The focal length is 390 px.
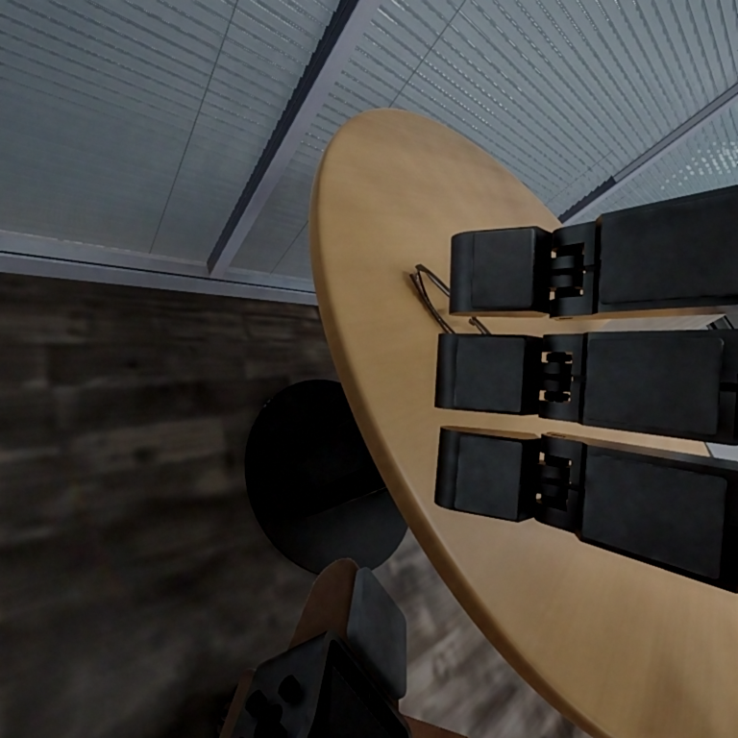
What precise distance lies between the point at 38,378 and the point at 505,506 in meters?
0.996

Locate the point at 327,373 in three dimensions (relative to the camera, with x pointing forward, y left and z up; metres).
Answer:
(1.298, 0.138, -0.014)

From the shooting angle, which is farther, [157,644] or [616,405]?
[157,644]

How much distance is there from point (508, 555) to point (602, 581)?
148mm

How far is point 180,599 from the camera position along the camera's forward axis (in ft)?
2.595

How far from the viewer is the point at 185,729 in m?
0.711

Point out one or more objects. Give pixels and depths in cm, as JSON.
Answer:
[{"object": "glasses", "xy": [452, 331], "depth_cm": 42.2}]

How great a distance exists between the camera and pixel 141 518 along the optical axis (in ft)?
2.664

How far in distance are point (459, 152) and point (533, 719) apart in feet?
5.121

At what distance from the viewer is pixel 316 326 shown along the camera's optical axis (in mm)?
1365

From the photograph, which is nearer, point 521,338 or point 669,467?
point 669,467

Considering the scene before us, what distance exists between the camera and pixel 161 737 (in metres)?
0.688

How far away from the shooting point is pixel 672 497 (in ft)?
0.355

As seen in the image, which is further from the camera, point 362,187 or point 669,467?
point 362,187

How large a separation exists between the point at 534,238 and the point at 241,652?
0.981 m

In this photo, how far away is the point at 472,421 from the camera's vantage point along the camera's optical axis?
38.2 centimetres

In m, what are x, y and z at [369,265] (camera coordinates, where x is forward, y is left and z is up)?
(0.394, 0.000, 0.104)

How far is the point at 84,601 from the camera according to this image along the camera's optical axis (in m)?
0.705
